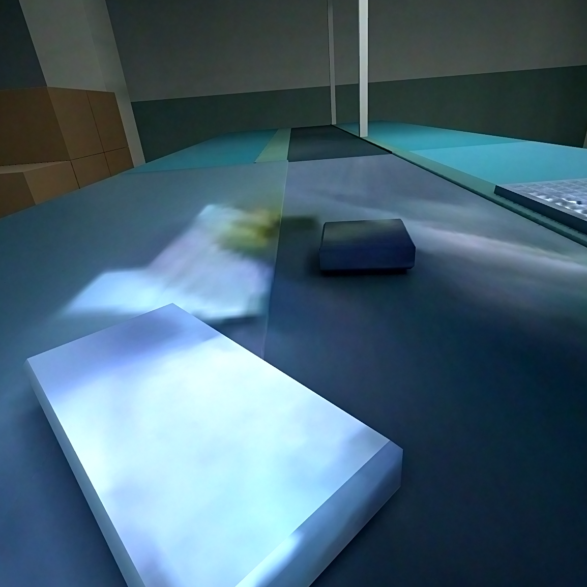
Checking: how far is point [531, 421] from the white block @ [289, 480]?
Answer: ~13.5 centimetres
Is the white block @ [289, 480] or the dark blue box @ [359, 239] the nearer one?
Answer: the white block
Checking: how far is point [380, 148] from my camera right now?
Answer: ~136.5 centimetres
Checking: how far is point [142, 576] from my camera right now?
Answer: ~10.6 centimetres
